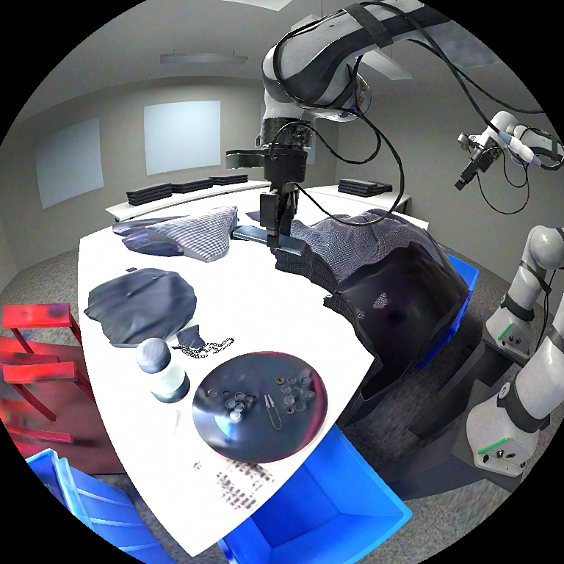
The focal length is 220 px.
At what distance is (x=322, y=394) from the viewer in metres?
0.36

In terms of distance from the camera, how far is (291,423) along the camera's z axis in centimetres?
32.4

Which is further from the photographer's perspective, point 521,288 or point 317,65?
point 521,288

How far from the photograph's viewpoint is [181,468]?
232 mm

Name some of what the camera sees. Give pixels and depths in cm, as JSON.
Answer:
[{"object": "dark fabric pouch", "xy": [164, 300], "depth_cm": 52.8}, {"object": "red rimmed dark dish", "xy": [254, 436], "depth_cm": 29.9}, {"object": "printed paper slip", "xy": [241, 483], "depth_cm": 22.6}, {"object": "cylindrical container", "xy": [158, 353], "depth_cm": 30.2}, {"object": "blue phone", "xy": [249, 233], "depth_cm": 42.0}, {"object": "dark garment", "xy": [393, 276], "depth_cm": 53.2}]

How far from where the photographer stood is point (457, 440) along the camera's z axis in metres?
0.23

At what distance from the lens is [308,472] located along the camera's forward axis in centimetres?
70.1

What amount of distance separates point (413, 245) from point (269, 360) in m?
0.55

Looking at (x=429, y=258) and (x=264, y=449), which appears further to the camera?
(x=429, y=258)

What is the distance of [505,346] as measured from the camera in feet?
1.29

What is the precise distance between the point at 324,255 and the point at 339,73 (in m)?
0.52

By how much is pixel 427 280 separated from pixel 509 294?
32.8 cm

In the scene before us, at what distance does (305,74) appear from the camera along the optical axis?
0.15m

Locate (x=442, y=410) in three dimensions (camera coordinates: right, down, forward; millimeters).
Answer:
(718, 577, 652)

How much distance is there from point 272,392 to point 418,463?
0.54 meters

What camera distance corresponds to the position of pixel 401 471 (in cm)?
44.9

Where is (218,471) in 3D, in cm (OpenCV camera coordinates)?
(-10.1, 30.3, 23.9)
